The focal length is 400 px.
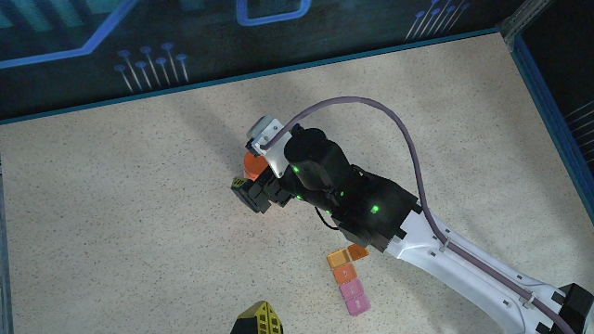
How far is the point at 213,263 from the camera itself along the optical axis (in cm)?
72.7

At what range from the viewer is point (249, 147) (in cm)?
56.0

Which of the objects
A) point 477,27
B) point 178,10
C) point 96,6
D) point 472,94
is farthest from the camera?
point 477,27

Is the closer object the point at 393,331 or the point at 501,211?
the point at 393,331

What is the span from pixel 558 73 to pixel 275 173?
737 millimetres

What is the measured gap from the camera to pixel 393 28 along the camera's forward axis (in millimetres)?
870

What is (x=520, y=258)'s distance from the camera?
79.6cm

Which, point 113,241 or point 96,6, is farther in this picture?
point 113,241

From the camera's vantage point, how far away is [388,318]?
0.732m

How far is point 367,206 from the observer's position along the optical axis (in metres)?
0.479

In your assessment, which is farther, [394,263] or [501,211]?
[501,211]

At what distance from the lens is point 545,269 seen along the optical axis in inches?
31.30

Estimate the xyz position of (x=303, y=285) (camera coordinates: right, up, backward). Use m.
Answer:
(0.011, -0.216, -0.733)

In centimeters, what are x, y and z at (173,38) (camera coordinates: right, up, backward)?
(-21.5, 22.3, -69.7)

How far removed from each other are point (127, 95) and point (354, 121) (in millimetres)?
469

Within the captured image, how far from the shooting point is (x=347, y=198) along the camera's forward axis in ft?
1.670

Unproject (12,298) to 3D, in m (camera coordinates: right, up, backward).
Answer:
(-0.476, -0.220, -0.672)

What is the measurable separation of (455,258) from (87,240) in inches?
24.00

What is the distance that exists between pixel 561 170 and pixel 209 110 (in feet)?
2.498

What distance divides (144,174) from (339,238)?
15.32 inches

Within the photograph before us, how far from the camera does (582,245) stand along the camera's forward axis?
820mm

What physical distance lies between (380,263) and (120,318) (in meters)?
0.470

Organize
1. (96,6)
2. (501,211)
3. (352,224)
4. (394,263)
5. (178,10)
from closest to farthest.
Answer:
(352,224), (96,6), (178,10), (394,263), (501,211)
